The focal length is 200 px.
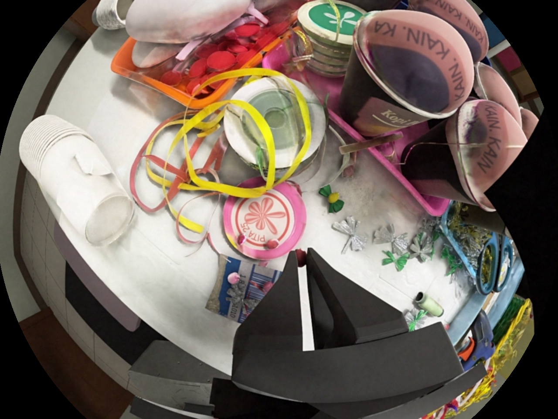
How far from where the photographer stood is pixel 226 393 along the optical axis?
0.057 meters

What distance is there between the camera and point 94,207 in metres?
0.102

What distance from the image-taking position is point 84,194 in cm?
10.1

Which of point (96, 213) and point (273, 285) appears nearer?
point (273, 285)

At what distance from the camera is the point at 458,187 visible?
8.9cm

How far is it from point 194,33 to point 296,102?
0.329ft

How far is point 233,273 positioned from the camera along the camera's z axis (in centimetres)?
15.6

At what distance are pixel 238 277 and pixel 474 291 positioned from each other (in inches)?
12.75

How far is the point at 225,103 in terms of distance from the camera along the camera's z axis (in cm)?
11.9

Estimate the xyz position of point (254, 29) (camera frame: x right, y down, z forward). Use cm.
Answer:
(-2.2, -15.7, 11.9)

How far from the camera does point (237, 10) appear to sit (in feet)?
0.297

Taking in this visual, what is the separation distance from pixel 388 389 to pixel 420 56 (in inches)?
4.67

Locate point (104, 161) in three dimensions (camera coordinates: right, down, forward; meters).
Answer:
(-0.172, -0.047, 0.134)

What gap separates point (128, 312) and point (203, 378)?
262mm

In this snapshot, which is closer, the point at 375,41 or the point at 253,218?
the point at 375,41

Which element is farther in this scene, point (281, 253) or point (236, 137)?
point (281, 253)

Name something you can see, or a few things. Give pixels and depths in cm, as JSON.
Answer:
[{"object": "pink domed cup", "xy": [392, 74], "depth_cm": 6.4}, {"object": "blue scissors", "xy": [495, 246], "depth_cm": 13.5}]

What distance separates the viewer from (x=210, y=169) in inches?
6.14
